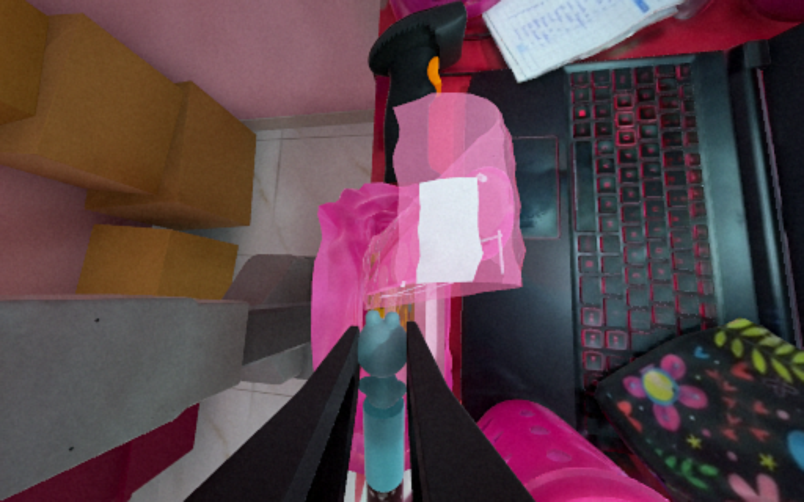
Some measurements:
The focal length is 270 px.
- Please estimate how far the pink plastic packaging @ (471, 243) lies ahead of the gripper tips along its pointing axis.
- 0.6 cm
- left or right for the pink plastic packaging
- Right
